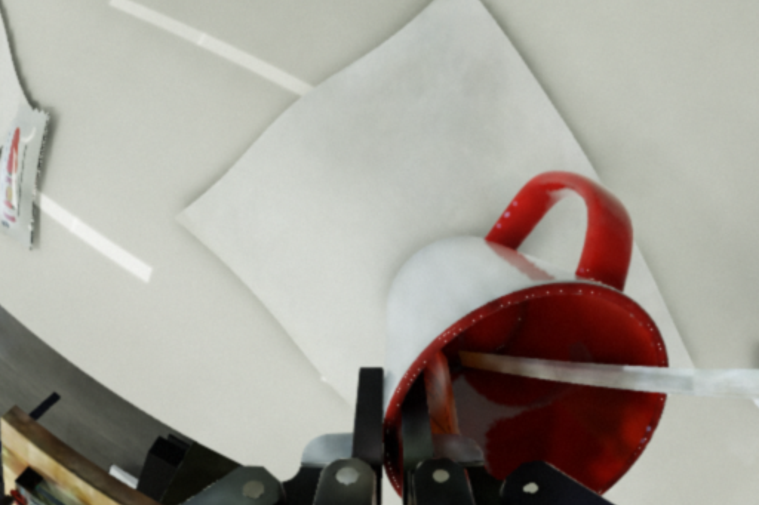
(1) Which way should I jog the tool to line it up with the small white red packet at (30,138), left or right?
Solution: left
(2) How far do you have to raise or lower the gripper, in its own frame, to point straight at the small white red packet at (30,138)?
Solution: up 0.083 meters
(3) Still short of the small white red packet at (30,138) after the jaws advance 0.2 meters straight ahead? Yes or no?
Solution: no
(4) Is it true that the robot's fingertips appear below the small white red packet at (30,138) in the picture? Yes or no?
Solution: yes
